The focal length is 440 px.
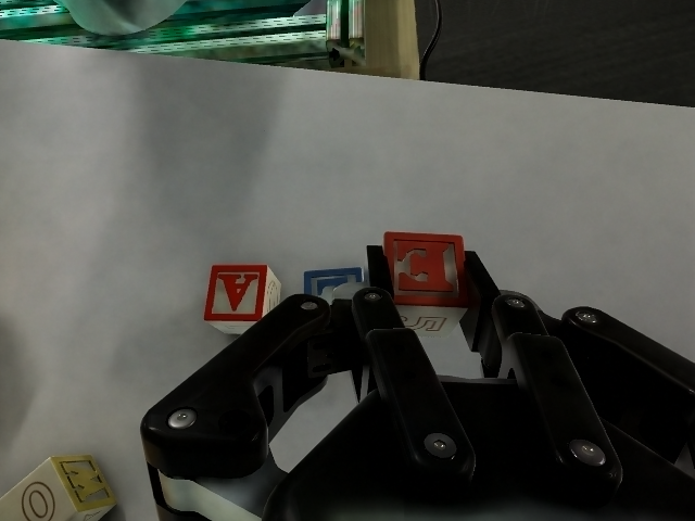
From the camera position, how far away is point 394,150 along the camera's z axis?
0.925 feet

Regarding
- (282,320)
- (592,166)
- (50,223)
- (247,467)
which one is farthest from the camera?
(50,223)

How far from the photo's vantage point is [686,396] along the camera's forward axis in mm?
99

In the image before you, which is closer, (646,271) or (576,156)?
(646,271)

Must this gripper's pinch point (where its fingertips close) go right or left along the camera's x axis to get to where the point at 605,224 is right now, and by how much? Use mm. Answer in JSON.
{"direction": "right", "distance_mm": 119}

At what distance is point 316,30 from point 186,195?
278 millimetres

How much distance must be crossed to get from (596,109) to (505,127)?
5.9cm

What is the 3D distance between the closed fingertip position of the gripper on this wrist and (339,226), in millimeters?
100

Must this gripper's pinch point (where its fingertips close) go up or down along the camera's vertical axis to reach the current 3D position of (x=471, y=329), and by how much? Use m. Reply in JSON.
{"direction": "down", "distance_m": 0.018}

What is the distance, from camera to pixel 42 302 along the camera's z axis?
0.264 metres

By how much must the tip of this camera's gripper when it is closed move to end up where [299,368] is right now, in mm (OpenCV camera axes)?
(-41, 26, -49)

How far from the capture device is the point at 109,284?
265mm

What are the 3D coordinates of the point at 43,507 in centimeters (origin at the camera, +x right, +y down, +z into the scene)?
(-13.3, 10.8, 19.3)

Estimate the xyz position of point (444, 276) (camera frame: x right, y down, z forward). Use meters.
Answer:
(0.034, 0.006, 0.156)

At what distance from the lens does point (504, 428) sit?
88mm

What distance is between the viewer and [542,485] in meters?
0.076

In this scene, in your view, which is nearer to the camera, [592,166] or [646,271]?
[646,271]

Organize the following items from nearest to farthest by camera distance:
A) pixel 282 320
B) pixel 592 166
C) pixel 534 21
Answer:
pixel 282 320
pixel 592 166
pixel 534 21

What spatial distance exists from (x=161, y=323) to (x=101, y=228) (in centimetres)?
8.1

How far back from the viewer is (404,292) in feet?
0.502

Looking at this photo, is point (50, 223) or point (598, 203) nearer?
point (598, 203)

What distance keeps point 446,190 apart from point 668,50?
1.873 meters

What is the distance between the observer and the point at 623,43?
1.627 meters

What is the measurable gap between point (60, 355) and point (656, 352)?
281mm

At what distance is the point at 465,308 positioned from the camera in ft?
0.494

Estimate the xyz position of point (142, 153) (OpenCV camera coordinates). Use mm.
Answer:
(-139, -73, 299)

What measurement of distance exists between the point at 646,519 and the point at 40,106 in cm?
40.5
